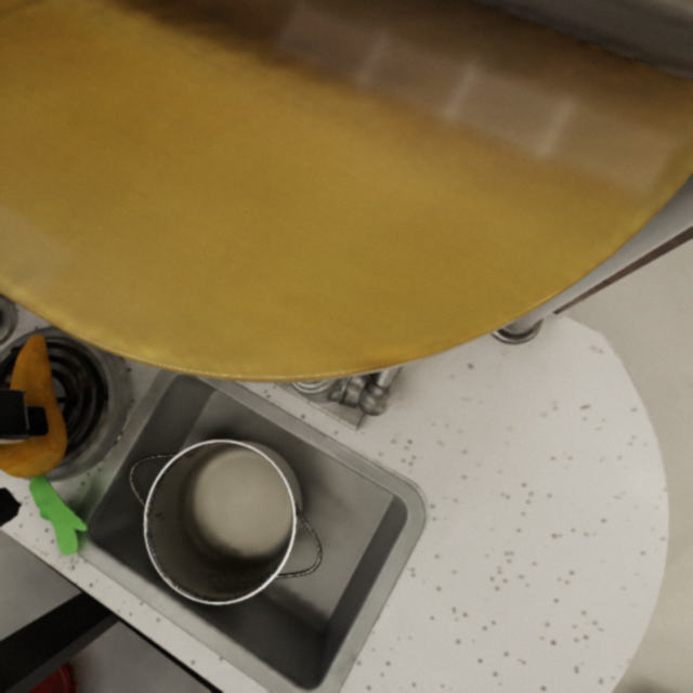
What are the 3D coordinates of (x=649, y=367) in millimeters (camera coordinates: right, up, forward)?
(619, -43, 861)

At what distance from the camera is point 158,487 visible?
0.359 meters

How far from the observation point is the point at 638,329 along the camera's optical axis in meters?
0.874

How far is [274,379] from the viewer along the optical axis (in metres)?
0.104

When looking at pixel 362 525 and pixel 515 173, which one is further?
pixel 362 525

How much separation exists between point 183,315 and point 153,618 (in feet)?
1.108

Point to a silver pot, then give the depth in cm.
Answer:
(247, 495), 40.5 cm

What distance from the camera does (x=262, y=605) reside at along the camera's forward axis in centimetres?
37.7

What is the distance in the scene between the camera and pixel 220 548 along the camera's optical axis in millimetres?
400

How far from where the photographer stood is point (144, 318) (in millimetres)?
110

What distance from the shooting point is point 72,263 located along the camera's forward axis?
0.114 metres

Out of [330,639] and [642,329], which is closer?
[330,639]

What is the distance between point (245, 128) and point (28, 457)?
1.040ft

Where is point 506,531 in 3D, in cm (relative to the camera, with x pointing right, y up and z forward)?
(12.1, -14.0, 31.9)

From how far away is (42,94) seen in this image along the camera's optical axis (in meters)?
0.124

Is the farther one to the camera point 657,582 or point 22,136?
point 657,582

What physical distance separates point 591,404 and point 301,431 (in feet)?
0.751

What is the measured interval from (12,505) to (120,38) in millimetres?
208
